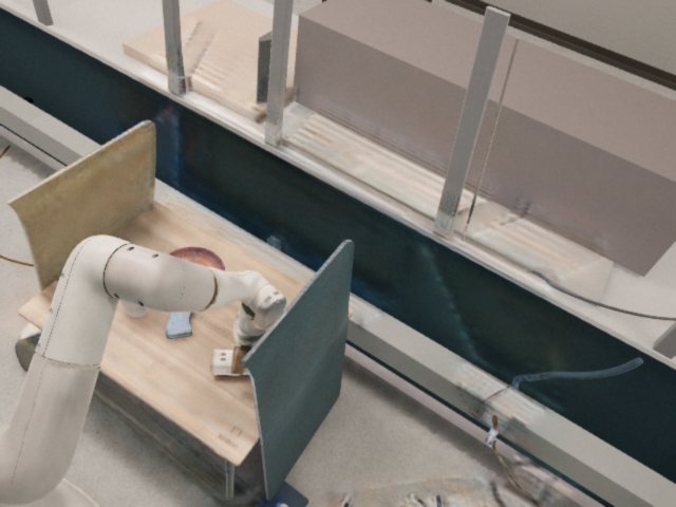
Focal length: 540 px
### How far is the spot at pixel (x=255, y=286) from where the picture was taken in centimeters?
125

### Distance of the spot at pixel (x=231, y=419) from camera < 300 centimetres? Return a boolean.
true

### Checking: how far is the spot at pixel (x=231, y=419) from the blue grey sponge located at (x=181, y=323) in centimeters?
33

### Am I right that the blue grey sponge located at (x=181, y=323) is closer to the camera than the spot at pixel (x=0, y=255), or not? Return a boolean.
true

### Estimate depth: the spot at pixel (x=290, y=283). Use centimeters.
175

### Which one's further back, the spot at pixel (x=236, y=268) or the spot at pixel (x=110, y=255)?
spot at pixel (x=236, y=268)

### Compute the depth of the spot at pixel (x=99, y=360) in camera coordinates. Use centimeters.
99

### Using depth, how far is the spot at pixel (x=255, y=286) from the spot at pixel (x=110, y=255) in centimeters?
38

